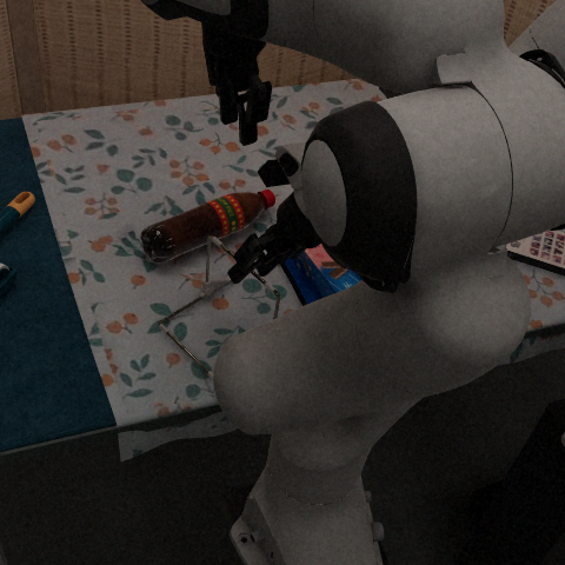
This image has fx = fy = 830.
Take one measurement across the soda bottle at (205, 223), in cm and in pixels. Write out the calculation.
Real span ≈ 24.6 cm
Endpoints: (142, 249), (274, 196)
Apparent span = √((274 − 142)² + (249 − 196)²) = 142 px
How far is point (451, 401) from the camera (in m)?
2.13
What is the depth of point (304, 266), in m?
1.35
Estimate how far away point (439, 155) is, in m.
0.49
